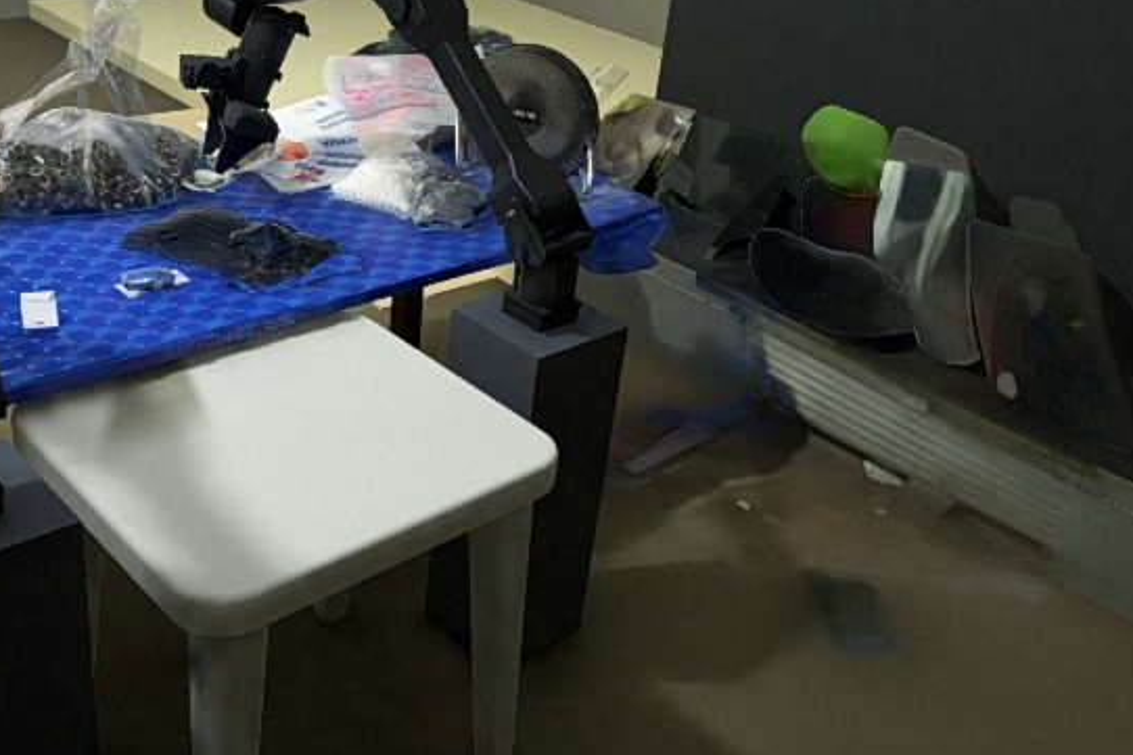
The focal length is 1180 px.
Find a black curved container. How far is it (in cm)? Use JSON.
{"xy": [837, 283], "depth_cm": 191.8}
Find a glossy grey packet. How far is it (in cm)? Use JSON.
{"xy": [943, 176], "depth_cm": 183.6}
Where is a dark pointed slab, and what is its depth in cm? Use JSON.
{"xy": [1092, 360], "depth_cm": 168.6}
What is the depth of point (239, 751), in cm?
97.4
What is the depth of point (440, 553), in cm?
143.9
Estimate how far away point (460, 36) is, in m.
1.279
